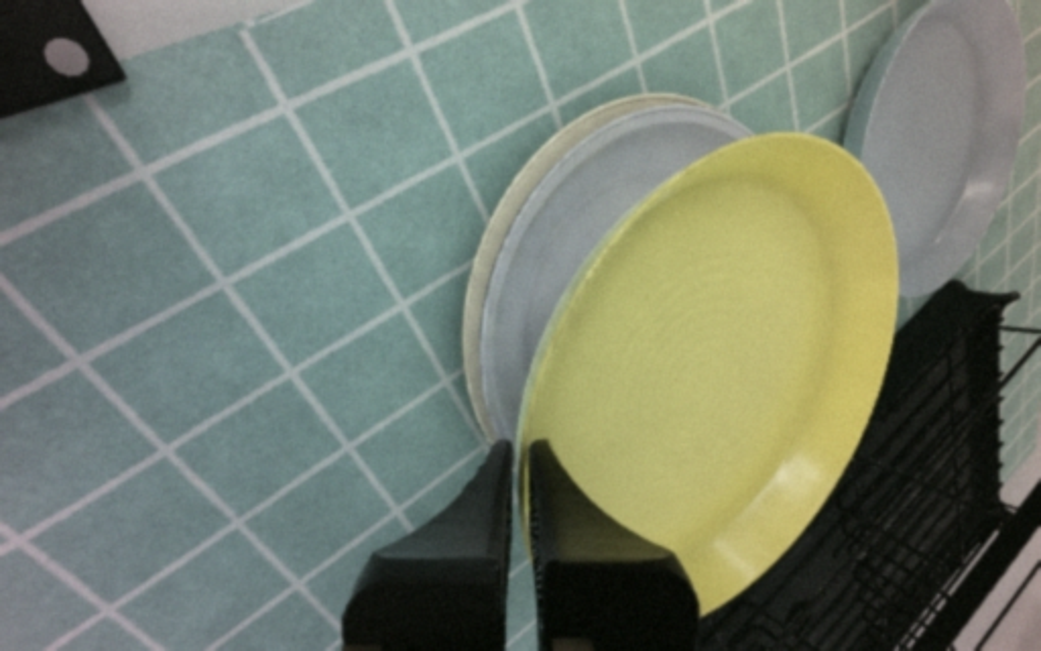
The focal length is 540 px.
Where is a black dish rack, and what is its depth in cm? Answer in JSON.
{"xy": [1003, 554], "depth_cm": 27.2}
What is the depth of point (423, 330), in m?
0.22
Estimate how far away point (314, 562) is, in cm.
22.5
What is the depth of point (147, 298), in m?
0.17
